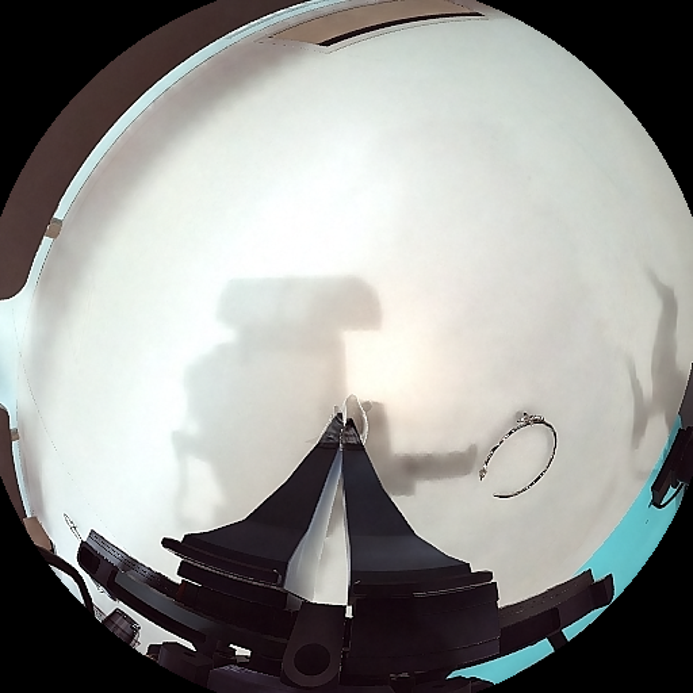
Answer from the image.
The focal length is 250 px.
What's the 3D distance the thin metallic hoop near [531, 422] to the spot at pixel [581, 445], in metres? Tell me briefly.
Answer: About 0.075 metres apart.
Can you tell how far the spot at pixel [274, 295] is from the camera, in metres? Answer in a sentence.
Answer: The spot at pixel [274, 295] sits about 0.121 metres away.
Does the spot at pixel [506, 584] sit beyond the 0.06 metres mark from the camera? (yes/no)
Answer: Yes.
